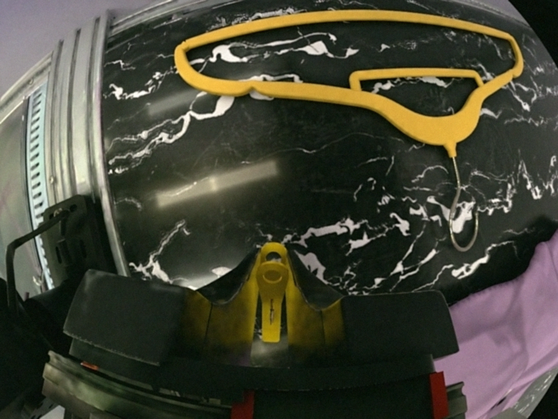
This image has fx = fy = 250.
Q: Out of the point at column 395, row 256 and the yellow clothes peg at column 273, row 284, which is closer in?
[A] the yellow clothes peg at column 273, row 284 [B] the point at column 395, row 256
A: [A]
Q: Which has the larger distance to the camera, the yellow hanger at column 407, row 121 or the point at column 190, row 418?
[A] the yellow hanger at column 407, row 121 [B] the point at column 190, row 418
A: [A]
Q: If I'm looking through this camera, how far away is the point at column 73, row 136?
[A] 10.2 centimeters [B] 6.2 centimeters [C] 17.0 centimeters [D] 3.7 centimeters
A: [C]
